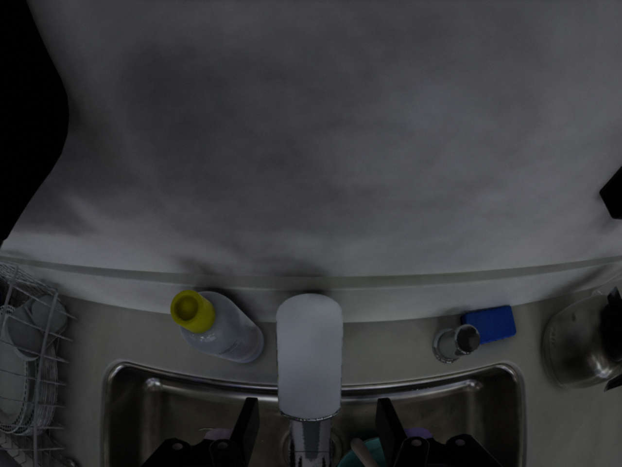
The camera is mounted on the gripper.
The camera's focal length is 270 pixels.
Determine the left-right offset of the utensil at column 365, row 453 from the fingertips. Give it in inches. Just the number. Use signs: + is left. -3.3
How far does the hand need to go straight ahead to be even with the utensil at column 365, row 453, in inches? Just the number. 7.9
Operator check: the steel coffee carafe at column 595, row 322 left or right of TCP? right
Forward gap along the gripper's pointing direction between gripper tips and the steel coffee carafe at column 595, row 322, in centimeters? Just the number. 9.5
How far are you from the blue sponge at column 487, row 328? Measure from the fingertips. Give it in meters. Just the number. 0.353
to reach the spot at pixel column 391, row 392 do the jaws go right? Yep
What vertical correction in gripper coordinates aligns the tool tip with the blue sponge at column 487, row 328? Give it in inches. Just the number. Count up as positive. -1.9
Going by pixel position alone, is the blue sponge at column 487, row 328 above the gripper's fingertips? Yep
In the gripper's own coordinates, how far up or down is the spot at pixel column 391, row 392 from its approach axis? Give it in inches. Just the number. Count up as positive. -7.6
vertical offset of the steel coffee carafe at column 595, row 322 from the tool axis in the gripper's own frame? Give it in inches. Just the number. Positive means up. -1.4
